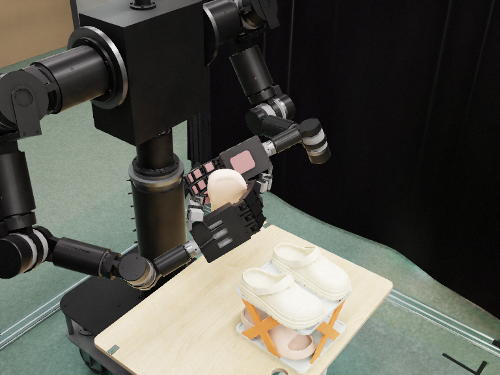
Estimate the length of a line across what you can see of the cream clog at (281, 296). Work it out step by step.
True span ≈ 11.7 cm
Edge pixels: (268, 314), (294, 281)
Span in the image = √((294 - 268)² + (314 - 281)²) = 42 px
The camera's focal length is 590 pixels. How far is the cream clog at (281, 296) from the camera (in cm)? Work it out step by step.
Depth = focal length × true span / span in the image = 590 × 11.7 / 42 = 164.4 cm
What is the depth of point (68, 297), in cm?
225.2
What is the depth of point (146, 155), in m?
1.801
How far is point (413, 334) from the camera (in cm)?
265.6
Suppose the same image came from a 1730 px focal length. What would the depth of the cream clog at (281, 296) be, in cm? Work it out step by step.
Depth = focal length × true span / span in the image = 1730 × 11.7 / 42 = 481.9 cm
